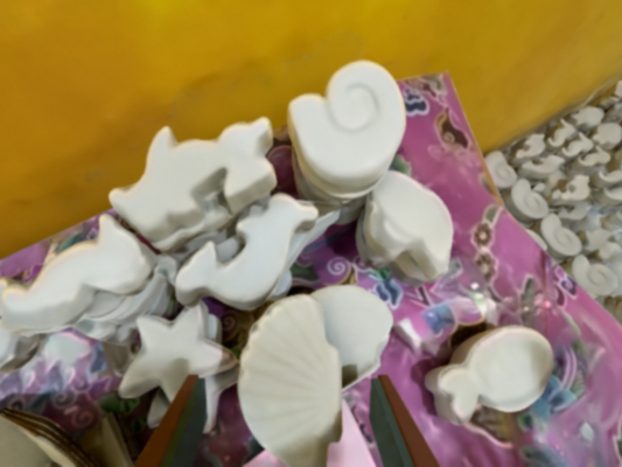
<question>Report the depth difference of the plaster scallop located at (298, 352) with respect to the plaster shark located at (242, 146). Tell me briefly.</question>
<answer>Just about -4.1 cm.</answer>
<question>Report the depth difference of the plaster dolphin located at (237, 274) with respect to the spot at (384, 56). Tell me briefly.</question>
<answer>Just about -19.6 cm.</answer>
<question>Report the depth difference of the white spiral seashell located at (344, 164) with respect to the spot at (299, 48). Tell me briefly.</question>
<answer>Just about -11.6 cm.</answer>
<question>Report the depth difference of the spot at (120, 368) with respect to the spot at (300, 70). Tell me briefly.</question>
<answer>Just about -11.0 cm.</answer>
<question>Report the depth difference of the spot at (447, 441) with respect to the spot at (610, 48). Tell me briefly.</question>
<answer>Just about -46.4 cm.</answer>
